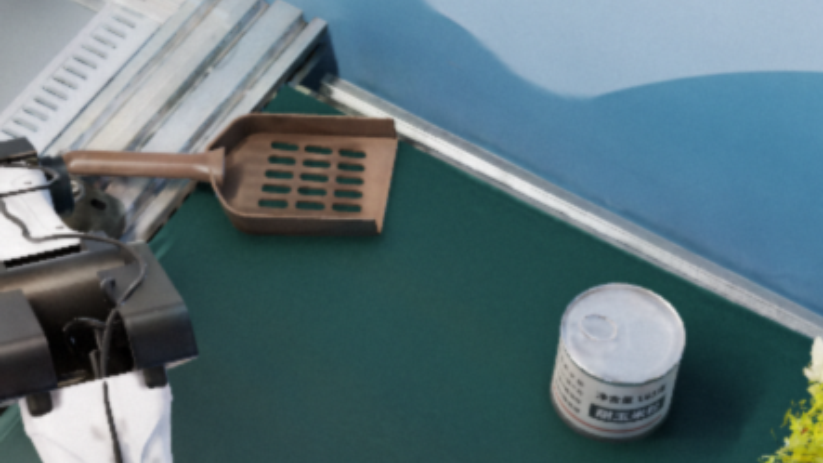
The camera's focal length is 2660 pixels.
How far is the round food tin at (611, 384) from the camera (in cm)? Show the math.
Actual span: about 9.5 cm
Edge pixels: (598, 440), (634, 286)
Span in the image = sqrt((634 - 598)^2 + (440 - 286)^2) = 158 px
Depth = focal length * actual span / span in the image = 2660 * 9.5 / 158 = 159.9 cm
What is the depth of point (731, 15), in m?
1.60
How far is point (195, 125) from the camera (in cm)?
172.2
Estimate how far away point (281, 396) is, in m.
1.59
